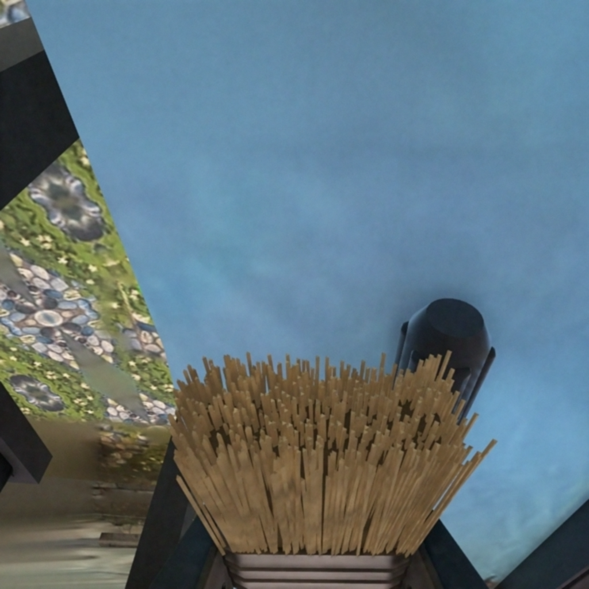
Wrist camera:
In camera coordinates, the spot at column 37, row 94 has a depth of 19.1 cm.
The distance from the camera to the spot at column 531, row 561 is 20.3 cm.
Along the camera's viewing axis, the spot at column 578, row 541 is 16.6 cm out.
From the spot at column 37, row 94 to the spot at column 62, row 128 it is 2.2 cm.
